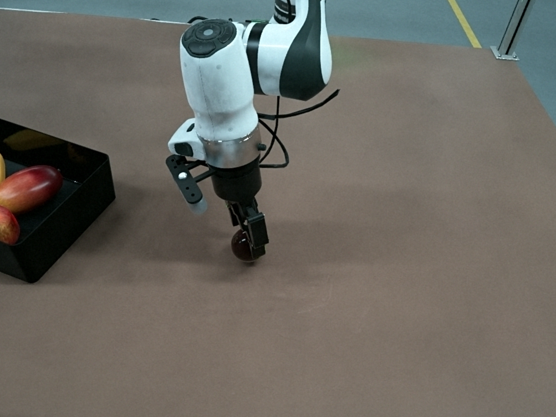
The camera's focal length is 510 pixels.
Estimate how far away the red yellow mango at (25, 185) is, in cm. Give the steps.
True span ~ 6.8 cm
Edge pixels: (18, 171), (36, 208)
Span in the image = sqrt((36 - 18)**2 + (208 - 171)**2) = 41 px
Depth = focal length * true span / span in the image = 510 * 6.8 / 41 = 84.6 cm
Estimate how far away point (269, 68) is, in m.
0.68
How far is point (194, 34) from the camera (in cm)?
62.3
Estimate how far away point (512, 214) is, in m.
1.06
